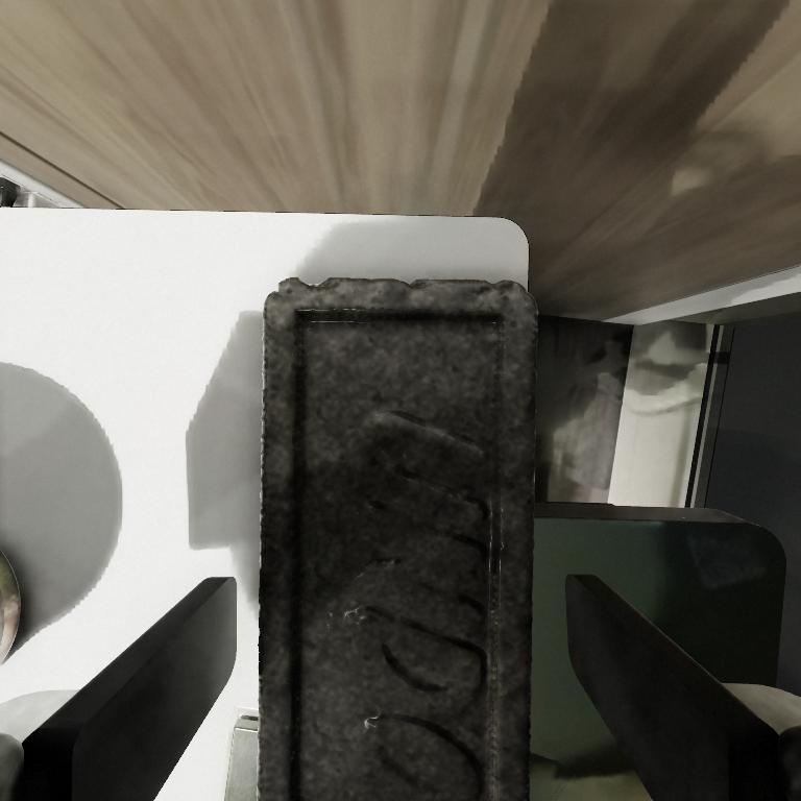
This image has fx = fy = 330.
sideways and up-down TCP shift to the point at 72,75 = 247 mm left, 298 mm up
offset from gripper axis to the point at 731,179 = 290 mm right, 248 mm up
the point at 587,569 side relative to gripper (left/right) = right
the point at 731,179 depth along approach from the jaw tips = 202 mm
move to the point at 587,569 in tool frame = 79 mm right, 20 mm down, 58 mm forward
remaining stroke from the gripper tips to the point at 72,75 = 159 mm
